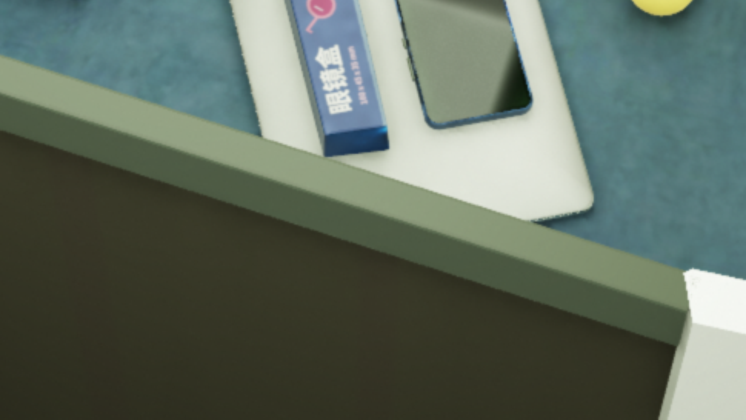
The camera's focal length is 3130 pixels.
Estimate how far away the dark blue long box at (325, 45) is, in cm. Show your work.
Physical size ≈ 5.1 cm
Edges: (297, 52), (367, 36)
Apparent size = √((367 - 297)² + (52 - 36)²) = 72 px
Distance from the camera = focal length × physical size / apparent size = 3130 × 5.1 / 72 = 221.7 cm
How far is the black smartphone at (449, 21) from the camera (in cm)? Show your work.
Physical size ≈ 7.7 cm
Edges: (403, 34), (507, 5)
Apparent size = √((507 - 403)² + (34 - 5)²) = 108 px
Distance from the camera = focal length × physical size / apparent size = 3130 × 7.7 / 108 = 223.2 cm
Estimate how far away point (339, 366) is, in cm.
113.8
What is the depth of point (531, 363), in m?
1.075
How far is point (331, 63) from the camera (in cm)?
212.1
